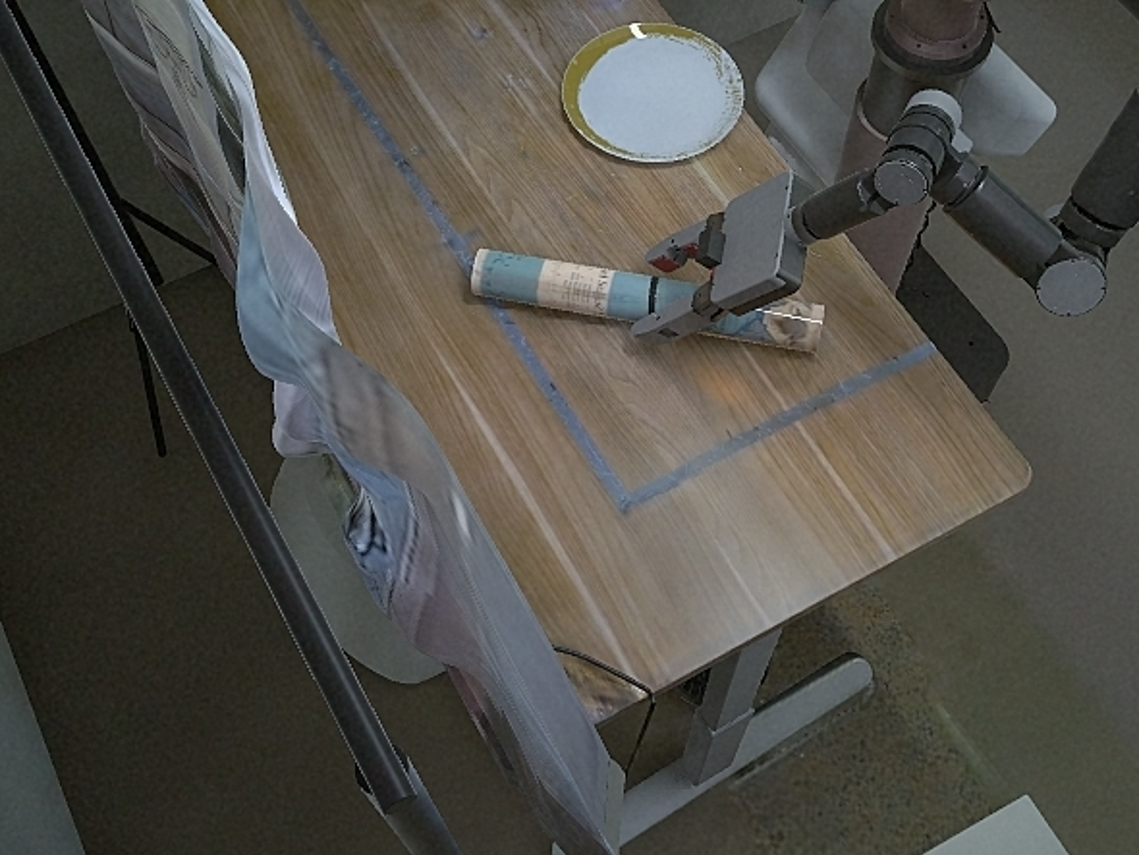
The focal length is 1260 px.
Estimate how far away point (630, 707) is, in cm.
143.6
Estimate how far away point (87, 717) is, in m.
2.304
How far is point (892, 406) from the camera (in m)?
1.603
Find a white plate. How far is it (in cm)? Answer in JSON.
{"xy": [618, 78], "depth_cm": 184.3}
